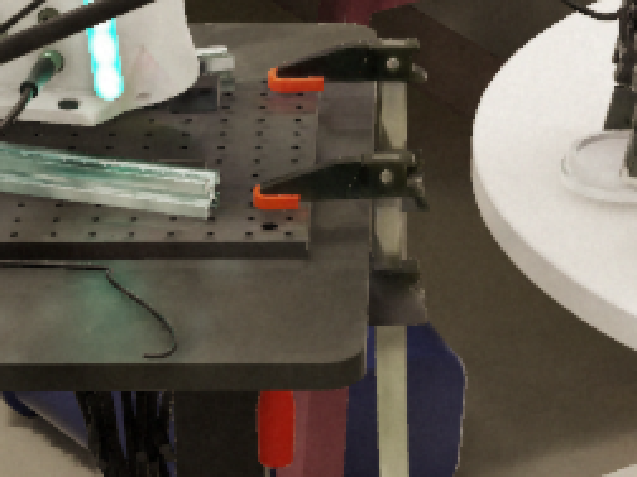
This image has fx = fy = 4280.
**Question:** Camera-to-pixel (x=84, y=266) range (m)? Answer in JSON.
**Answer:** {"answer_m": 2.75}

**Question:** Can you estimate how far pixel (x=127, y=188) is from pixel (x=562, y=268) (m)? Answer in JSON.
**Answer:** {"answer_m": 0.30}

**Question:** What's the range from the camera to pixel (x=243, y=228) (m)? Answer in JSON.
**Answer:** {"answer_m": 2.78}

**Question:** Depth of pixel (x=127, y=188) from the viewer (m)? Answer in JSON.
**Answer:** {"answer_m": 2.82}

